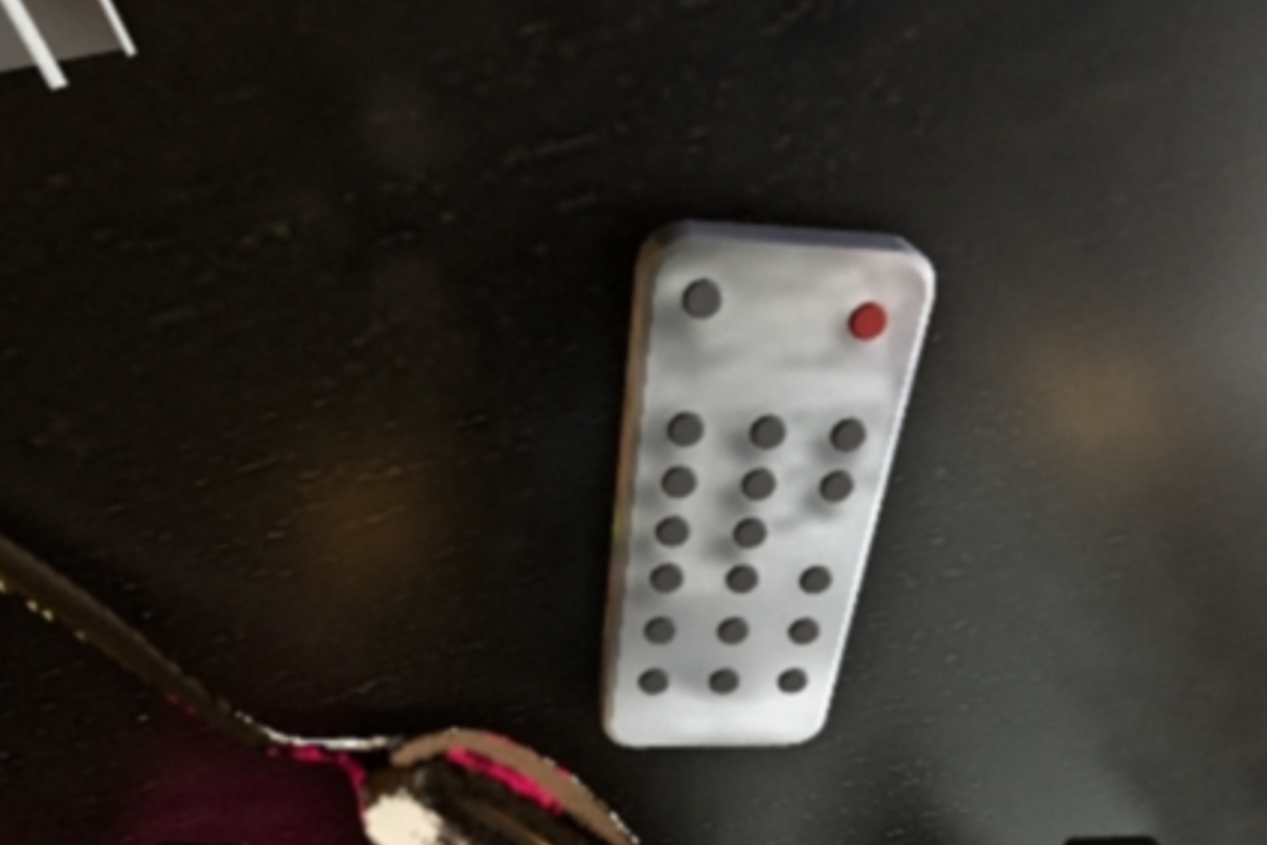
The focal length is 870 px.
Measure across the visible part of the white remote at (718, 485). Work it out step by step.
True size ≈ 4.4 cm
Opposite edges: (617, 477), (880, 500)
Size in the image = √((880 - 617)² + (500 - 477)²) = 264 px
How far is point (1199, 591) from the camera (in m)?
0.18
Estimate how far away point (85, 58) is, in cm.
11.1
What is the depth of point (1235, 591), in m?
0.18
